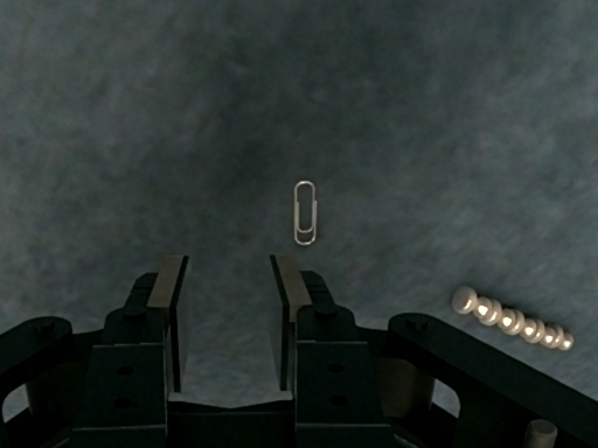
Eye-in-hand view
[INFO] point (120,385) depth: 8.0 centimetres
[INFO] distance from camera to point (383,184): 19.7 centimetres
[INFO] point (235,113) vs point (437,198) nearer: point (235,113)
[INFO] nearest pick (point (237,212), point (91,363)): point (91,363)
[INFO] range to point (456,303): 23.2 centimetres
